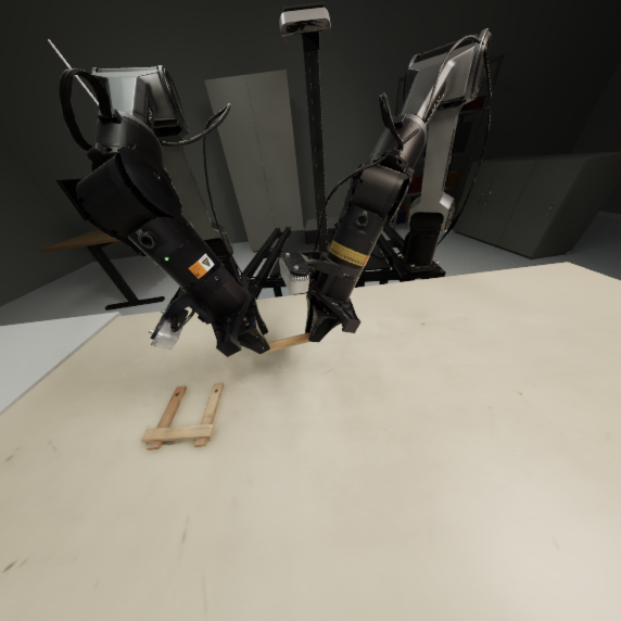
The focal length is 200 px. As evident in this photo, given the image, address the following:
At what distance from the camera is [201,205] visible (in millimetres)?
467

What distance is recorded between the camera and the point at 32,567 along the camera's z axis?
0.644ft

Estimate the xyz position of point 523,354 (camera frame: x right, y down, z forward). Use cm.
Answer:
(39.0, 8.6, 37.7)

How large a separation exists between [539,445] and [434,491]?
6.15 inches

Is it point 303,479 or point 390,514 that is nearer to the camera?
point 390,514

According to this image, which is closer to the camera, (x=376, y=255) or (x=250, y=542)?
(x=250, y=542)

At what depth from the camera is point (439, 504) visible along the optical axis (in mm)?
218

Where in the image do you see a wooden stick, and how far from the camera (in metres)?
(180, 393), 0.361 metres

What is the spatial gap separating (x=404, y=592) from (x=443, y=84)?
0.570 metres

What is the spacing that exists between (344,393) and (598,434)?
326mm

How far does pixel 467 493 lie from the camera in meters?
0.224

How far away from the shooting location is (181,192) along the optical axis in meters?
0.438

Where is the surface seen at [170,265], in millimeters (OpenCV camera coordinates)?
(-147, -45, 212)

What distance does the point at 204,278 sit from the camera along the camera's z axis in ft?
0.754

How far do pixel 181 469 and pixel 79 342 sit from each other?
53.6cm

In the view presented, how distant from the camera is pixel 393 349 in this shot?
1.364 ft

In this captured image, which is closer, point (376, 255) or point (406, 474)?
point (406, 474)

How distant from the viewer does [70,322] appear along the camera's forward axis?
61.9 cm
